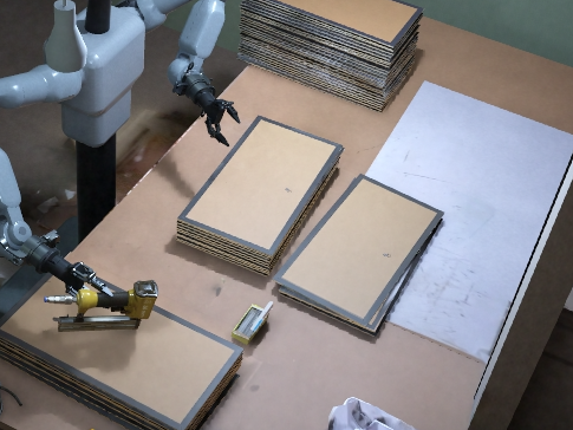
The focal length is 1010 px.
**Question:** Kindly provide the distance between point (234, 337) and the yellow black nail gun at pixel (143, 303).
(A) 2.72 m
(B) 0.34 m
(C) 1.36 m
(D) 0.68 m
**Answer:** (B) 0.34 m

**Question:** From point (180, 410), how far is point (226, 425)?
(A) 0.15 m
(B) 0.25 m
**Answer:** (A) 0.15 m

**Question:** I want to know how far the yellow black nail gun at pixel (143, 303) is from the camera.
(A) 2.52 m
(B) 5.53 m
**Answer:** (A) 2.52 m

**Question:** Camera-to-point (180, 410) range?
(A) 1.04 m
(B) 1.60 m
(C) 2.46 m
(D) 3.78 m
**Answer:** (C) 2.46 m

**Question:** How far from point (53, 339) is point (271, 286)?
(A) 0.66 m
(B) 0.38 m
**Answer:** (A) 0.66 m

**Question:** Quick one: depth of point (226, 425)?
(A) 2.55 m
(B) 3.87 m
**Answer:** (A) 2.55 m

